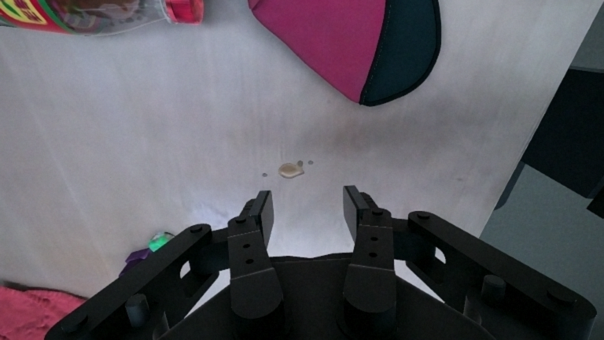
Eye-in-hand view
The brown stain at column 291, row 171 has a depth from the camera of 28.5 cm.
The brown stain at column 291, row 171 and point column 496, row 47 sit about 22.9 cm from each other.
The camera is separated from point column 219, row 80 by 23.7 cm.
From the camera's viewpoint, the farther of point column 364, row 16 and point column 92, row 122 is point column 92, row 122.
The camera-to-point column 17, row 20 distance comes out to 16.8 cm.
